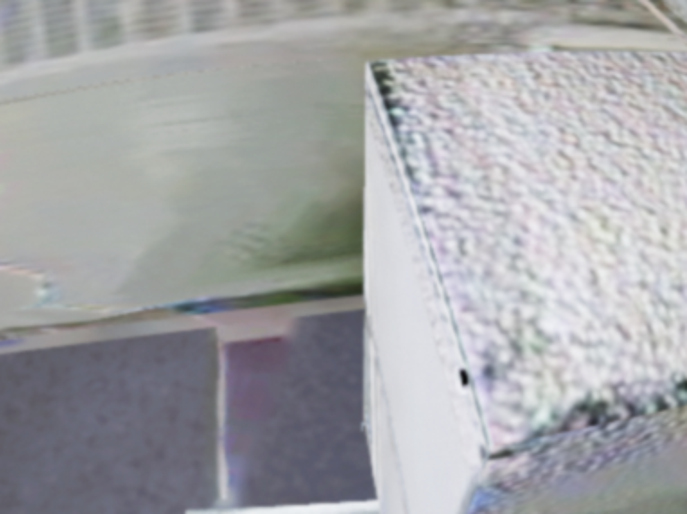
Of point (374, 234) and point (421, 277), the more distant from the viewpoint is point (374, 234).
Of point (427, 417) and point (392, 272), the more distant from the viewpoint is point (392, 272).
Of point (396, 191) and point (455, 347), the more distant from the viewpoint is point (396, 191).
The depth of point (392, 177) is 0.589 meters.
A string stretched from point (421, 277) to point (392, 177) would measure 0.112 meters.
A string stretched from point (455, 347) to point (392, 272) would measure 0.193 meters.
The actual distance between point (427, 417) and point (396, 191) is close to 0.183 meters.
